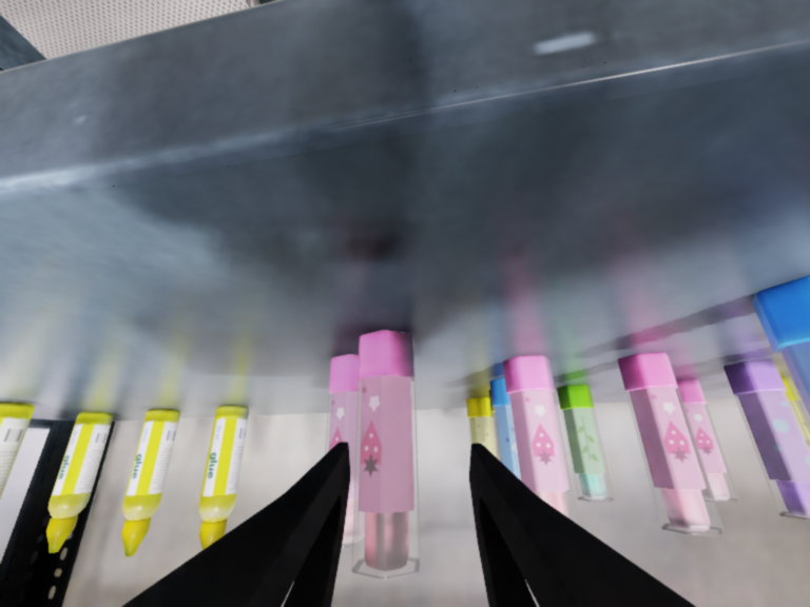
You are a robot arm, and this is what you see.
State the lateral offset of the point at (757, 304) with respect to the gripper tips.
right by 10.4 centimeters
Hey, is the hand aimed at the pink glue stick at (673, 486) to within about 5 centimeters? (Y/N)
N
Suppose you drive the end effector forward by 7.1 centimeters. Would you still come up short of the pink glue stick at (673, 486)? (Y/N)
N
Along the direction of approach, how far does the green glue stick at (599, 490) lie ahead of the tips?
9.0 centimeters
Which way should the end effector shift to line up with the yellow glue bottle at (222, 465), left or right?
left
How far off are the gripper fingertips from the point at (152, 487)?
33.4 centimeters
